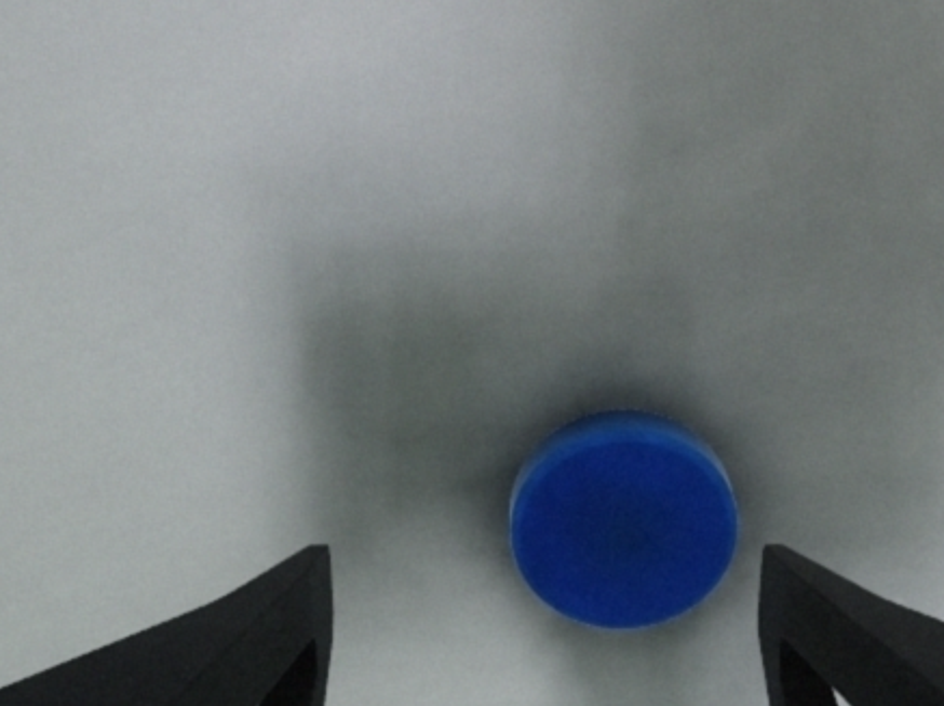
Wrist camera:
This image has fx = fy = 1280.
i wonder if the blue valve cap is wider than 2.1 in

No.

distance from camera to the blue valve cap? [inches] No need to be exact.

8 in.

